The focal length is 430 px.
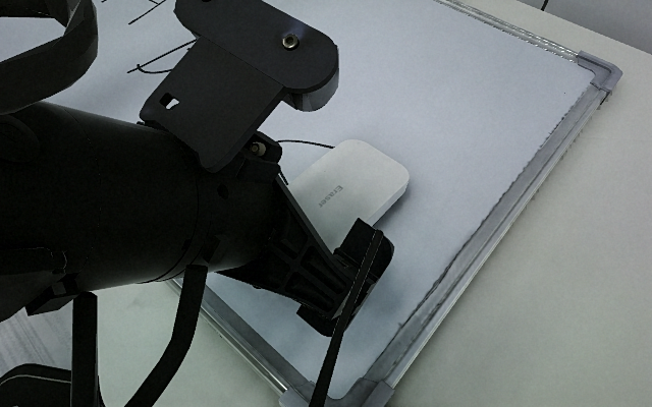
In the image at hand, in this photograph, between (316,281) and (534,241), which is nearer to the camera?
(316,281)

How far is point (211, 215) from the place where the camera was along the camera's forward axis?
0.15m

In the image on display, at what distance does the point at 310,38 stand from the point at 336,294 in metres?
0.10

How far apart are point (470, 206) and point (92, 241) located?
27.7 cm

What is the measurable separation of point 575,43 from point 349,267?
45.1cm

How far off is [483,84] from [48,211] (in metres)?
0.40

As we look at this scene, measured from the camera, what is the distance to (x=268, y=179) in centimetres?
18.8

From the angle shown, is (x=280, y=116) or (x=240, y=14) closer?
(x=240, y=14)

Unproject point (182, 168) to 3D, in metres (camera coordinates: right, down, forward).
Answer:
(-0.047, -0.012, 0.142)

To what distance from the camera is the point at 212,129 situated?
0.489ft

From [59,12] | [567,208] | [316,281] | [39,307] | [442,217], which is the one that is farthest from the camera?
[567,208]

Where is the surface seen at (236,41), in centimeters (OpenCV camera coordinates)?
(-3.3, -6.0, 15.8)

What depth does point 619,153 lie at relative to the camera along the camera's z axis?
0.39 m

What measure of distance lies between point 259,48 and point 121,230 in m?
0.08

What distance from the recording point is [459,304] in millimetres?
297

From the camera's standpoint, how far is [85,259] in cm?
11.2

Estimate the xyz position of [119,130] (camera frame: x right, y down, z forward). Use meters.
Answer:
(-0.061, -0.022, 0.128)

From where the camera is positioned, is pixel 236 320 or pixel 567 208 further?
pixel 567 208

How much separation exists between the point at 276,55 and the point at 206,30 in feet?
0.11

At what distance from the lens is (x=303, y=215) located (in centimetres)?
19.0

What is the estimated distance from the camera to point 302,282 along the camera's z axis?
0.624 feet

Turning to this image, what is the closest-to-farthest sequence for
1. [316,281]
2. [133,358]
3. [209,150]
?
1. [209,150]
2. [316,281]
3. [133,358]

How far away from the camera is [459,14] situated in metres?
0.48
